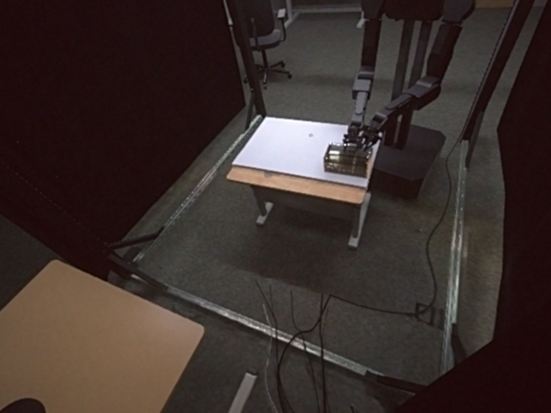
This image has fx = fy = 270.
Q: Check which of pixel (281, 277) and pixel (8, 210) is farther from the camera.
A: Pixel (281, 277) is the farther one.
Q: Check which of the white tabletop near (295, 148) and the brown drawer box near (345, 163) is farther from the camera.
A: The white tabletop is the farther one.
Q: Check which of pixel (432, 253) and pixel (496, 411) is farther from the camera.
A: Pixel (432, 253) is the farther one.
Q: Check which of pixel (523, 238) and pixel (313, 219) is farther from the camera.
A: Pixel (313, 219) is the farther one.
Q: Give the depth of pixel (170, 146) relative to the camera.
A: Looks like 225 centimeters.
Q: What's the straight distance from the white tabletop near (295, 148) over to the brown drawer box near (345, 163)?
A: Looks like 40 centimeters.
